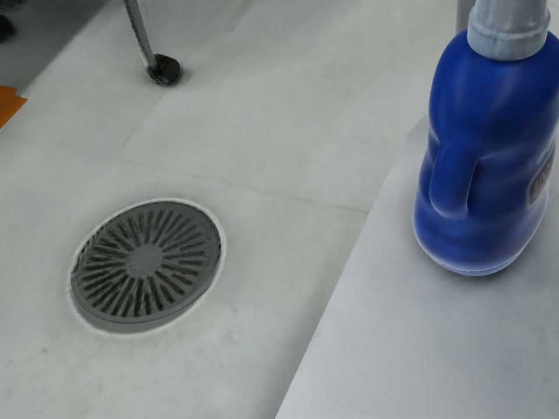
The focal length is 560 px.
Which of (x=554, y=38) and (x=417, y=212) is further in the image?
(x=417, y=212)

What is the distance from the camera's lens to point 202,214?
34.78 inches

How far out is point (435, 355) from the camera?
0.226m

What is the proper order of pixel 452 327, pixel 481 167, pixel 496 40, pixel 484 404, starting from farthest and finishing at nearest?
1. pixel 452 327
2. pixel 484 404
3. pixel 481 167
4. pixel 496 40

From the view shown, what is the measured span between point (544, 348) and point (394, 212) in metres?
0.091

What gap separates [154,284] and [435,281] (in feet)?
2.075

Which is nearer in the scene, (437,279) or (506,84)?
(506,84)

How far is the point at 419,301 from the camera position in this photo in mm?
242

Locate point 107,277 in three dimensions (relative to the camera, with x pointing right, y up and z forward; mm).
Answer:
(-253, -101, 846)

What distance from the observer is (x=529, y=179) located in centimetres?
20.1

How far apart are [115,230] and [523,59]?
2.644ft

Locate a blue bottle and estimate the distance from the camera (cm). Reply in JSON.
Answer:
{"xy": [504, 155], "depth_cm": 18.3}

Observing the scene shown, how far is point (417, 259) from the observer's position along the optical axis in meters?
0.254

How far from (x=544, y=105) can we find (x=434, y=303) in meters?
0.100

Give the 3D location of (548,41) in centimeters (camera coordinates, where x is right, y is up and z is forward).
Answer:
(8.7, 5.4, 17.6)

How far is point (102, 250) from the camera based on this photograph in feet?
2.885

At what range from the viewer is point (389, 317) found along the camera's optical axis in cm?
24.0

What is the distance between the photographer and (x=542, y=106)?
0.174 metres
